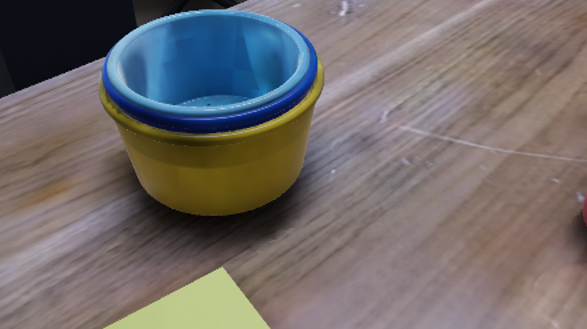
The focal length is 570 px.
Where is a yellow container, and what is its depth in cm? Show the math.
Pixel: (275, 151)
Opposite edges: (125, 147), (309, 130)
Span in pixels = √((309 − 125)² + (147 − 130)²) = 185 px
Real span ≈ 7.0 cm
Depth = focal length × real span / span in pixels = 570 × 7.0 / 185 = 21.6 cm
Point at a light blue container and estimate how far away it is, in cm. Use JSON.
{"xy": [208, 49], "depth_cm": 25.5}
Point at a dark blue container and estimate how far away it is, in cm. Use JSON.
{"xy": [190, 124], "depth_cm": 19.1}
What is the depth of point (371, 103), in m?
0.291
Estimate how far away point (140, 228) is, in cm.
22.6
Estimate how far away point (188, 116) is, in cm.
19.1
